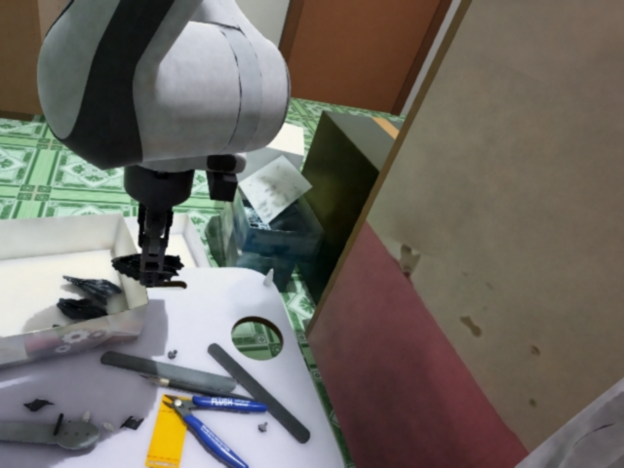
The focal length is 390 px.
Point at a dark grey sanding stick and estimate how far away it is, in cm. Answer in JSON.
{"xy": [218, 353], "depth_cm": 55.3}
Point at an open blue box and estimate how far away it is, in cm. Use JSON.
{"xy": [275, 197], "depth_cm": 104.6}
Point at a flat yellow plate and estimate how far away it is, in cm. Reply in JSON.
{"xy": [168, 447], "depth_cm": 44.3}
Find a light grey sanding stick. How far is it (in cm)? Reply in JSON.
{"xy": [216, 383], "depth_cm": 51.7}
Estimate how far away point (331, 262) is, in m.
0.988
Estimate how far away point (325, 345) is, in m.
0.872
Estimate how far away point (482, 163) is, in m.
0.503
